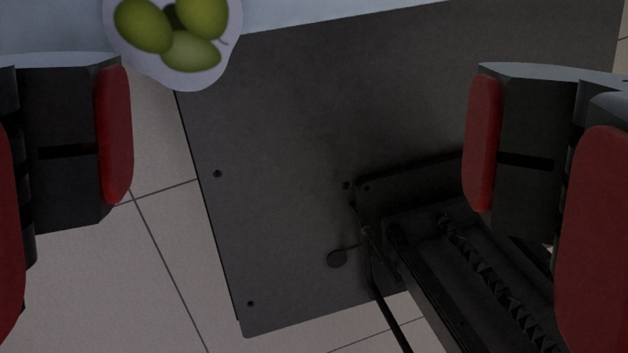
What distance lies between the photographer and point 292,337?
1.354 meters

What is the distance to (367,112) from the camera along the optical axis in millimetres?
623

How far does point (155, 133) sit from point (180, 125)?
45 millimetres

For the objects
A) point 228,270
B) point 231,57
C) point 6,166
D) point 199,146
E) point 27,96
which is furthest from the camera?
point 228,270

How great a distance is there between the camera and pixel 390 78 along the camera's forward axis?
0.610 metres

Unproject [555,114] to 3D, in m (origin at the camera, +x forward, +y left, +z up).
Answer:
(0.124, -0.053, 0.014)

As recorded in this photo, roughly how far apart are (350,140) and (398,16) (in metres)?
0.143

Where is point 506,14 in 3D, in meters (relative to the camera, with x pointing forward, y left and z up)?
(0.610, -0.208, 0.176)

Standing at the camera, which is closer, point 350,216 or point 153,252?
point 350,216

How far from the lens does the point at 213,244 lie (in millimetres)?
1156

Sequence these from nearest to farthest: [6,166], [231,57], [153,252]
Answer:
[6,166] → [231,57] → [153,252]

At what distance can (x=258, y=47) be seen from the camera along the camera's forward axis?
0.553 m

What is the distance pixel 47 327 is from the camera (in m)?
1.145

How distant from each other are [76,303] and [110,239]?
0.169m

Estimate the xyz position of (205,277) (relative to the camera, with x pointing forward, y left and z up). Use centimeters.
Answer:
(119.2, 22.9, -21.4)

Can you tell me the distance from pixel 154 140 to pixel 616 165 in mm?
990

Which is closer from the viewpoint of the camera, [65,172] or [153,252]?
[65,172]

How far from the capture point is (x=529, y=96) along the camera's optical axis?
12.7 cm

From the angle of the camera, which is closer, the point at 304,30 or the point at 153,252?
the point at 304,30

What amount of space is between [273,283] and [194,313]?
0.588 meters

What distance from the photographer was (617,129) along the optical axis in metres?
0.078

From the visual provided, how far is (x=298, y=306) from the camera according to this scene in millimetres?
741

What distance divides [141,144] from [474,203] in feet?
3.046
